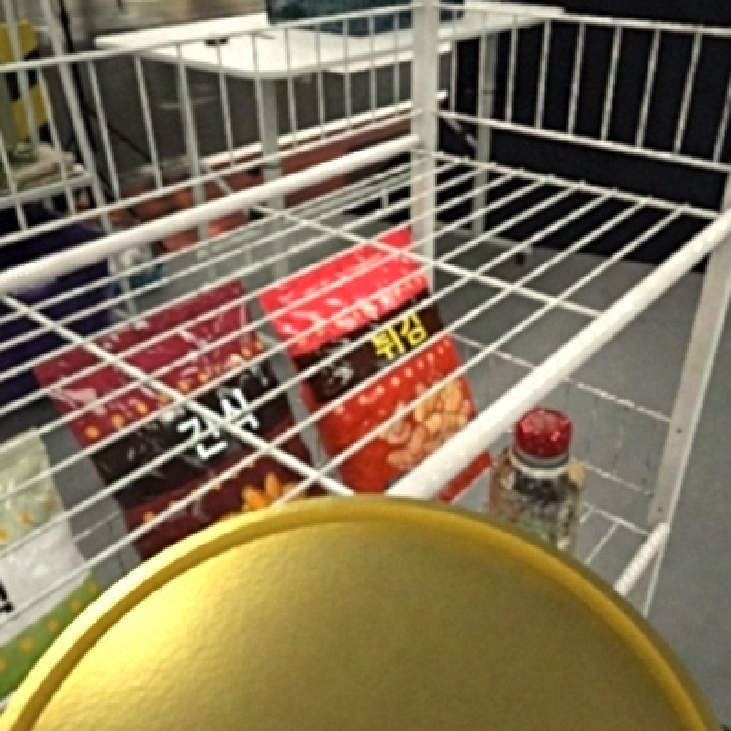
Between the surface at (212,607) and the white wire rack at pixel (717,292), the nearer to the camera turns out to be the surface at (212,607).
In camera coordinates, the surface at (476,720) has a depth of 7.7 centimeters.
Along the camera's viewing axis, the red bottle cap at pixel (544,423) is 48.6 centimeters out.
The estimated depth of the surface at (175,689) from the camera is 8.1 centimeters.
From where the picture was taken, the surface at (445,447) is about 23.9 centimeters away.
